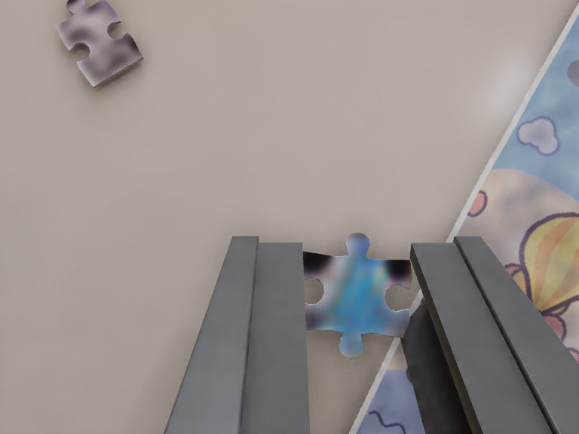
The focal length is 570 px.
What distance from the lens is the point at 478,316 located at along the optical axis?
0.080 meters

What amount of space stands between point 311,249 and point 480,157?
0.048m

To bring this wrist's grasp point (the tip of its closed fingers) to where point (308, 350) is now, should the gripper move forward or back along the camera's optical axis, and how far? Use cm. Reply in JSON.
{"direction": "forward", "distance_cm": 3.2}

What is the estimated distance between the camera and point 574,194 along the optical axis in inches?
5.37

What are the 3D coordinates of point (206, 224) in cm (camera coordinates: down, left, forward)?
(0.2, 2.0, 13.9)

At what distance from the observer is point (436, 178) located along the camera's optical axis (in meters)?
0.140

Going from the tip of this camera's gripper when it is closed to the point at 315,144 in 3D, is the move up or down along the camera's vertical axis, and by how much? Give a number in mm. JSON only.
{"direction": "up", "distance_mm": 33}

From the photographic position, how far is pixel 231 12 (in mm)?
149

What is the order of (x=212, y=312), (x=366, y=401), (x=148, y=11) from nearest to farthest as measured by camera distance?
1. (x=212, y=312)
2. (x=366, y=401)
3. (x=148, y=11)

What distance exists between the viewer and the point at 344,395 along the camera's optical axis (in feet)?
0.431

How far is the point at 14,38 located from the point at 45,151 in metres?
0.032

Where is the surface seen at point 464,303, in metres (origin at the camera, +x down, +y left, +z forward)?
(0.013, -0.025, 0.083)

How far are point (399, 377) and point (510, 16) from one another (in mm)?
96

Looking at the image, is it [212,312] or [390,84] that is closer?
[212,312]

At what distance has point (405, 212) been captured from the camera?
0.139m

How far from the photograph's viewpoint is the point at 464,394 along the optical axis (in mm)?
68

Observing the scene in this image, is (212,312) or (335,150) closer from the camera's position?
(212,312)

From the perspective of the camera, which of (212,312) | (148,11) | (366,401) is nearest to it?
(212,312)

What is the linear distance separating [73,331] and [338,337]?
62 millimetres

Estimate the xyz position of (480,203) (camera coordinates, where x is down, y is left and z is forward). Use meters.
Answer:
(-0.003, -0.046, 0.137)

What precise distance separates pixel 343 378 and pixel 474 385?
0.219 ft

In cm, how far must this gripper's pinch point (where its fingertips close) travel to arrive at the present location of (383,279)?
0.8

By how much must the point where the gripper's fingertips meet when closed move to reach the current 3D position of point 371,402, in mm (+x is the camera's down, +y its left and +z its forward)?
(27, -7, 27)

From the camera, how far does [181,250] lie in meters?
0.138

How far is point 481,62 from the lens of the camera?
0.478 ft

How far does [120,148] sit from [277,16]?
0.173ft
